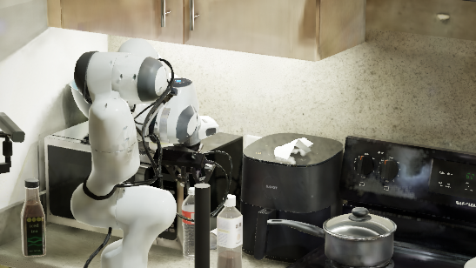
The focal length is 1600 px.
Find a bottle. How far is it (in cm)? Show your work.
Location: (232, 228)
Edge pixels: (216, 239), (242, 239)
Apparent size = 242 - 216 = 26 px
Physical size ≈ 7.0 cm
Distance = focal length × physical size / apparent size = 1600 × 7.0 / 26 = 430.8 cm
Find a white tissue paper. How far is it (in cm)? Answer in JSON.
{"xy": [302, 142], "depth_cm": 437.6}
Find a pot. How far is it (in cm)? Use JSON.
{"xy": [369, 254], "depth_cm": 418.3}
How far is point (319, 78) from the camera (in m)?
4.526
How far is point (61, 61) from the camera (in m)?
4.658
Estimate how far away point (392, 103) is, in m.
4.436
